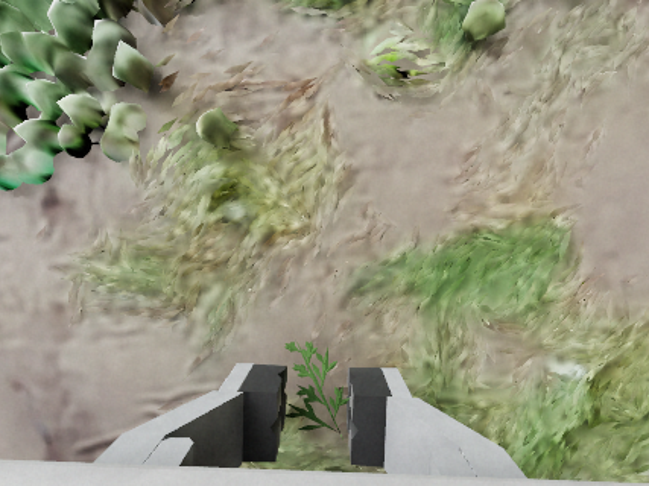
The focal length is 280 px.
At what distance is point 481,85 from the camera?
102mm

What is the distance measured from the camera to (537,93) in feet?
0.333

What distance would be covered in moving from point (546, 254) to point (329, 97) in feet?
0.319

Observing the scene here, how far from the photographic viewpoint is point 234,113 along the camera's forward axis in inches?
3.99

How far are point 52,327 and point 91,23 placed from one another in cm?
11.4

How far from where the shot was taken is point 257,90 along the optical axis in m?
0.103

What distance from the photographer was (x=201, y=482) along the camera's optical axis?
0.034 metres

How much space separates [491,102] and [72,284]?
172mm

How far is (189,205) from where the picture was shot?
102 millimetres

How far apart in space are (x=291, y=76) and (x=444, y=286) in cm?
9.6

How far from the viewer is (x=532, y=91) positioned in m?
0.102

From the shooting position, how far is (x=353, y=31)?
0.101 m

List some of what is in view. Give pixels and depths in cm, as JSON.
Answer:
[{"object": "small green sprig", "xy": [310, 397], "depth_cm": 8.4}]

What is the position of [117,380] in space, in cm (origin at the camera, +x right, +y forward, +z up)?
(-8.1, 11.0, -5.4)

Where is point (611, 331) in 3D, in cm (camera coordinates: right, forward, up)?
(10.5, 10.3, -3.3)
